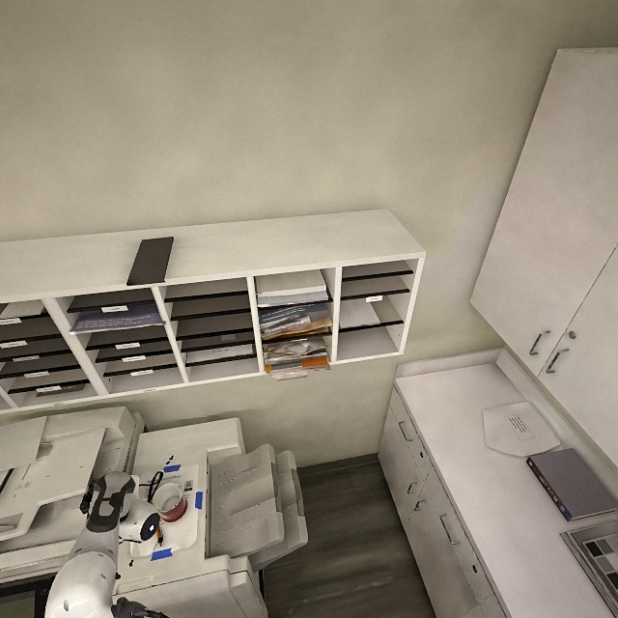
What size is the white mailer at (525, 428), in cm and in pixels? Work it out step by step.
Real size: about 30.6 cm
Endpoints: (485, 436), (549, 424)
Size in the image = sqrt((549 - 485)^2 + (436 - 424)^2) = 65 px
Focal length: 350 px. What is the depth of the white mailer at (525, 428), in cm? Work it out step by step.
Depth = focal length * real size / size in the image = 350 * 30.6 / 65 = 164.8 cm
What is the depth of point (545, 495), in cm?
138.9
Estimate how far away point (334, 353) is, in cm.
120.4
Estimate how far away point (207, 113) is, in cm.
96.9
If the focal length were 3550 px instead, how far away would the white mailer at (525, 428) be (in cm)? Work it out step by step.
Depth = focal length * real size / size in the image = 3550 * 30.6 / 65 = 1671.2 cm
